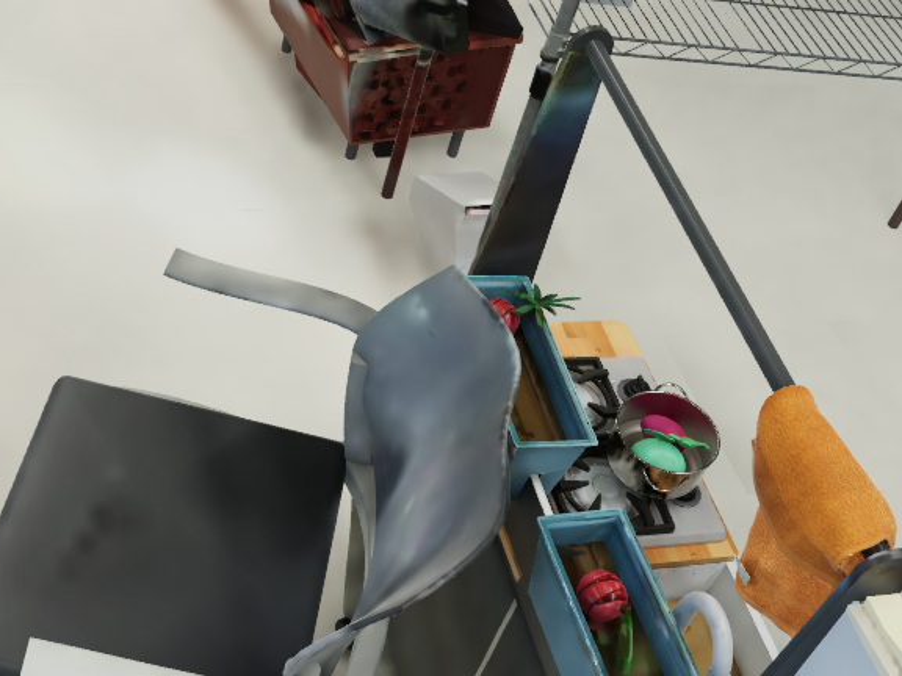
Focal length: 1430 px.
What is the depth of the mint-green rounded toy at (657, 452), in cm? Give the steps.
True span ≈ 6.4 cm
Edge pixels: (634, 444), (685, 463)
Span in pixels = √((685 - 634)² + (463 - 444)²) = 54 px
Distance from the camera = focal length × true span / span in pixels = 1430 × 6.4 / 54 = 169.5 cm
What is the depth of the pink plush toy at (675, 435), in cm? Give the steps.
True span ≈ 8.9 cm
Edge pixels: (640, 422), (710, 448)
Span in pixels = √((710 - 640)² + (448 - 422)²) = 75 px
Distance from the camera = focal length × true span / span in pixels = 1430 × 8.9 / 75 = 169.7 cm
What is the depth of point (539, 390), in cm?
166.7
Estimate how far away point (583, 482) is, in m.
1.715
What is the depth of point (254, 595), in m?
1.696
